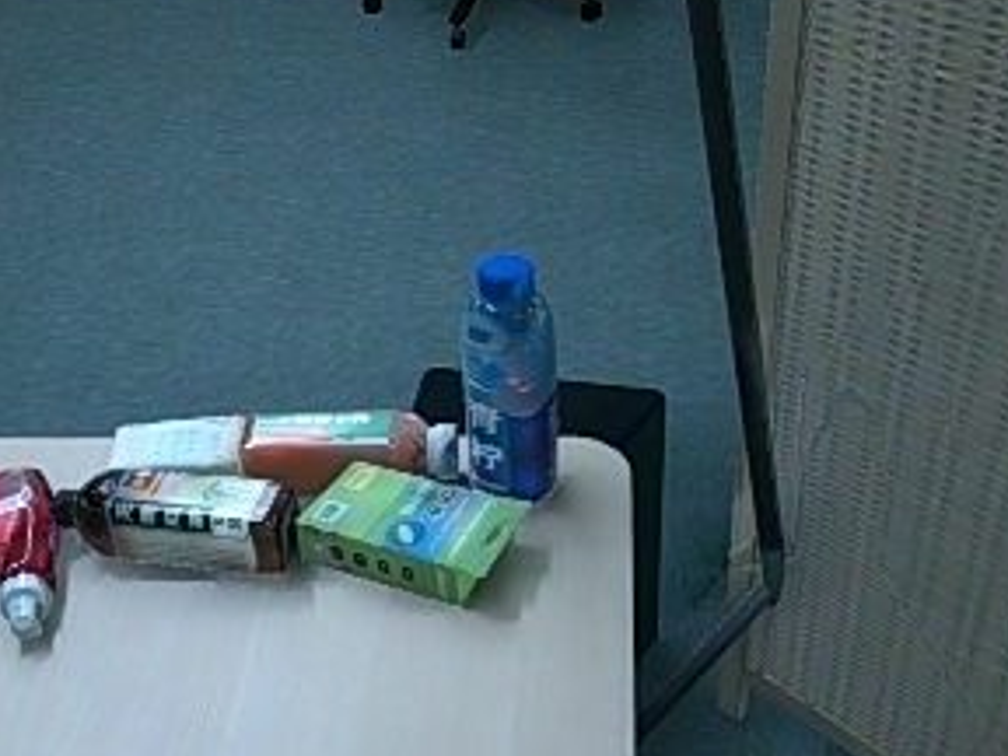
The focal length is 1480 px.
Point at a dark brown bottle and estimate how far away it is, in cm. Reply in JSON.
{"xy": [194, 512], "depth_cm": 108.7}
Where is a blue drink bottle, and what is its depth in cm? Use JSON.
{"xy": [519, 379], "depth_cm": 107.1}
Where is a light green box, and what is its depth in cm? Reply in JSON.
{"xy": [397, 551], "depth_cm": 106.7}
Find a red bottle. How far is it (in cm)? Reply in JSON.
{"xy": [5, 523], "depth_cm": 112.7}
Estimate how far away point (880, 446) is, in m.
1.545
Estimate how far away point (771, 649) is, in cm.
185.3
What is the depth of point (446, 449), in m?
1.149
